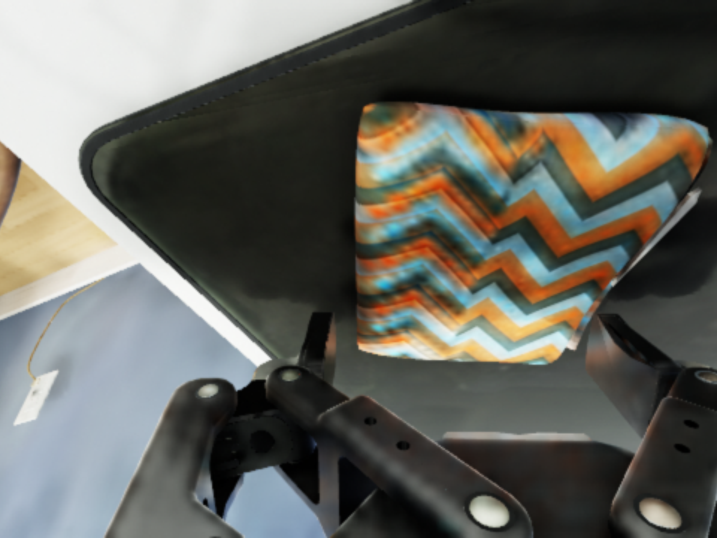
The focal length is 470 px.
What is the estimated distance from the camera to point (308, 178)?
4.96 inches

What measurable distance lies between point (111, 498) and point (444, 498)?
0.88m

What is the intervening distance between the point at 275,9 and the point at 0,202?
0.46m

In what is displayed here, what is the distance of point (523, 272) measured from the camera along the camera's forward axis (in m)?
0.14

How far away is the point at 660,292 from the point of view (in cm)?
16.5

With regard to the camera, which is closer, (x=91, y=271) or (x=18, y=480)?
(x=18, y=480)

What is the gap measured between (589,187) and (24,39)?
0.427 ft

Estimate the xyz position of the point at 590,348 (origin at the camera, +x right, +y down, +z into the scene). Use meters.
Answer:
(0.077, 0.026, 0.155)

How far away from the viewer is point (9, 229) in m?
1.20

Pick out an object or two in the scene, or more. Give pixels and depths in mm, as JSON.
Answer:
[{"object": "zigzag patterned pouch", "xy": [439, 223], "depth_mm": 120}]

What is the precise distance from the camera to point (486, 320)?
0.504 feet

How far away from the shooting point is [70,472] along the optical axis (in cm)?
85.1

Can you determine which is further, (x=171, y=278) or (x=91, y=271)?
(x=91, y=271)

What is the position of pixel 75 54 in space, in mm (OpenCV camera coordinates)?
(-63, -47, 104)

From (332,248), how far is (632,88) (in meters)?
0.09

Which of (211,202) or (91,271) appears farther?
(91,271)

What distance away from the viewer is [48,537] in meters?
0.78

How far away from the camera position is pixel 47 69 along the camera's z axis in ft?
0.35
